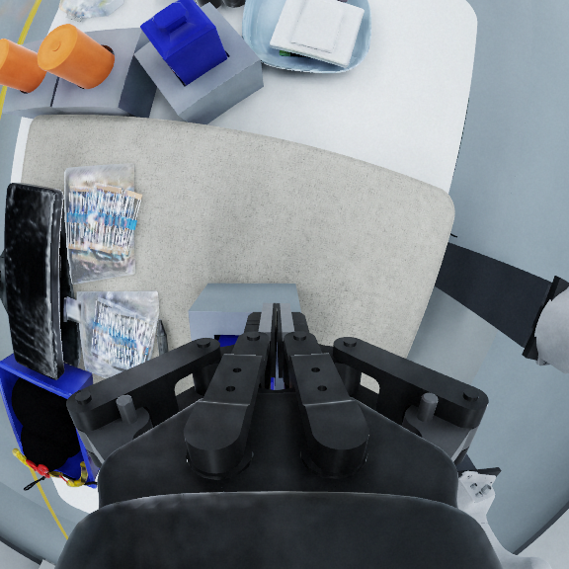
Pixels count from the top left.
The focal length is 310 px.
quick one: wrist camera frame, up or down for the fingers to point at the blue rectangular block at pixel column 171, row 35
=> Up.
quick one: wrist camera frame, up or down for the fingers to point at the black flat box at pixel column 54, row 326
=> Down.
quick one: wrist camera frame, up or down for the fingers to point at the white switch panel
=> Up.
quick one: wrist camera frame, up or down for the fingers to point at the orange cylinder at pixel column 96, row 62
=> Up.
quick one: wrist camera frame, up or down for the fingers to point at pixel column 316, row 41
=> Up.
quick one: wrist camera frame, up or down for the fingers to point at pixel column 110, row 72
=> Up.
Forward gap along the tool axis between gripper tips and pixel column 316, row 41?
=> 17 centimetres.
How far the fingers are from pixel column 442, row 219?
=> 24 centimetres.
